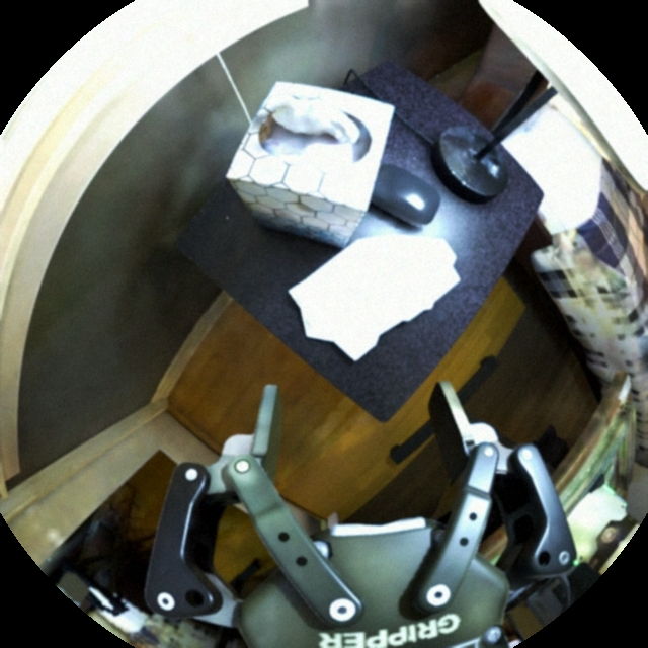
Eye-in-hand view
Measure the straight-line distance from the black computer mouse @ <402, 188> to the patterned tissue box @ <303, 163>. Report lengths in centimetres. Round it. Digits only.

14

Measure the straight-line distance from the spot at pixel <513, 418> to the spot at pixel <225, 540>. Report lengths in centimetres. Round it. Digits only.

139

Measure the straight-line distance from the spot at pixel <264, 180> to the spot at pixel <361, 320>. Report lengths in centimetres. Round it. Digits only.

18

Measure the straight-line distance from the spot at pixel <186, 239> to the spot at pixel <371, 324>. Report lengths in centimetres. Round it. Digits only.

26

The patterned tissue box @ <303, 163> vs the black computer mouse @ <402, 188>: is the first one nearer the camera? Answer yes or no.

yes

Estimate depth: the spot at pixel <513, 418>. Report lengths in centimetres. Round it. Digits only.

101

